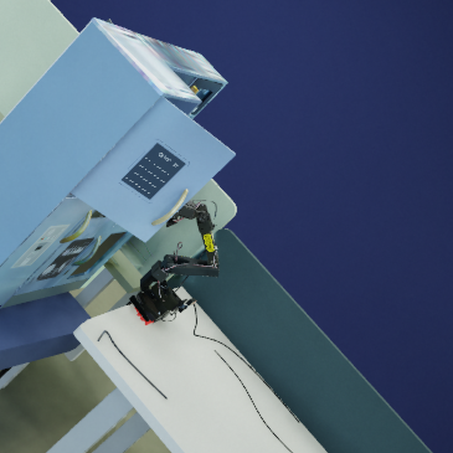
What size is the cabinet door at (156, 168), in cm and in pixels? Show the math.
True size ≈ 30.4 cm
Endpoints: (109, 219), (198, 125)
Size in the image = √((198 - 109)² + (219 - 125)²) = 129 px
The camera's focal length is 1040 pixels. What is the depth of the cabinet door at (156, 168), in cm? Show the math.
Distance = focal length × true size / size in the image = 1040 × 30.4 / 129 = 245.1 cm
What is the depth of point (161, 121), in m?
2.312
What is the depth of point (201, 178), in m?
2.425
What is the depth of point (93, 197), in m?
2.400
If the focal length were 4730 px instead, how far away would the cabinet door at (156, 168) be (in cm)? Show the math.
Distance = focal length × true size / size in the image = 4730 × 30.4 / 129 = 1114.7 cm
